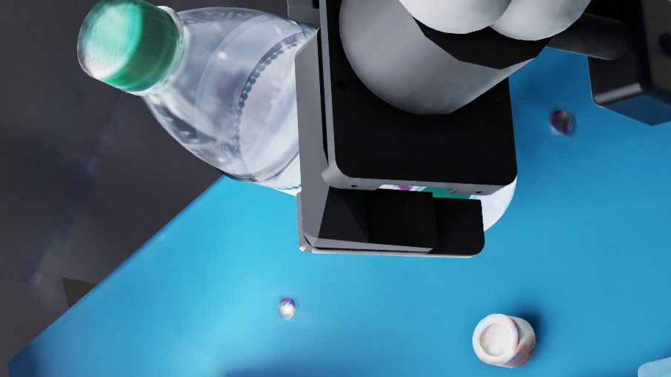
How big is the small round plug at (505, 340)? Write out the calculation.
Actual size ≈ 2.7 cm
Edge pixels: (473, 334), (534, 347)
Size in the image = √((534 - 473)² + (347 - 334)²) = 62 px
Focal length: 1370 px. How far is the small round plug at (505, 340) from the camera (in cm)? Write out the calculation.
Depth = focal length · actual size / size in the image = 1370 · 2.7 / 62 = 59.7 cm
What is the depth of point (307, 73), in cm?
45.8
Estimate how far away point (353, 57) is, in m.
0.440
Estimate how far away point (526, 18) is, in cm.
40.0
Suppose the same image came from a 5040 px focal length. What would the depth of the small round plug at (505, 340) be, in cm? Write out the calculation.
Depth = focal length · actual size / size in the image = 5040 · 2.7 / 62 = 219.5 cm
